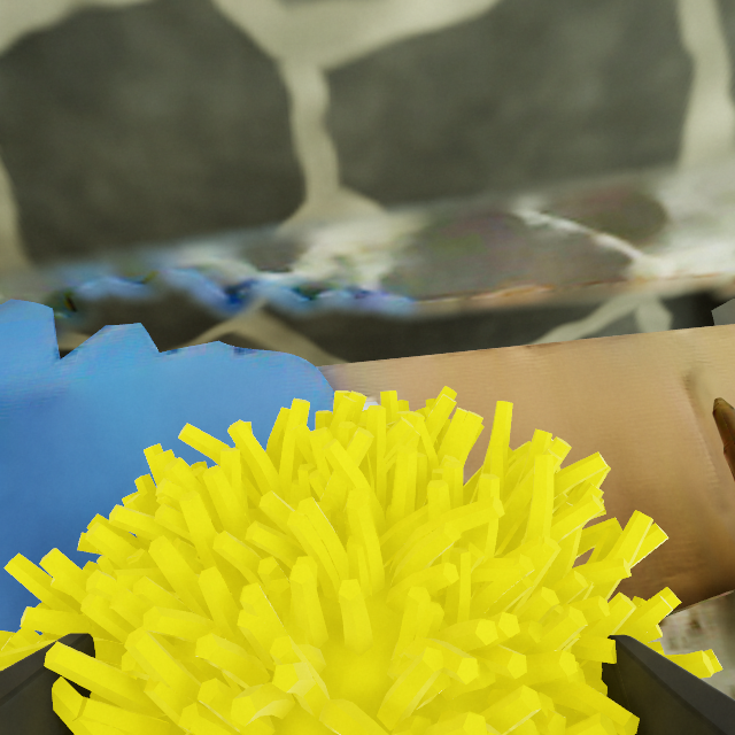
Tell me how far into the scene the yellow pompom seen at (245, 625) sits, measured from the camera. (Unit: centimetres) 7.1
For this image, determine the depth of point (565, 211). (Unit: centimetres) 33.1
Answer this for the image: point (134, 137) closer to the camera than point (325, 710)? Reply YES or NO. NO
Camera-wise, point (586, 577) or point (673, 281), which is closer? point (586, 577)
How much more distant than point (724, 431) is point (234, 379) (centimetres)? 3.7
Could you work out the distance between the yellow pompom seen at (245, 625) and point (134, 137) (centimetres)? 25.5
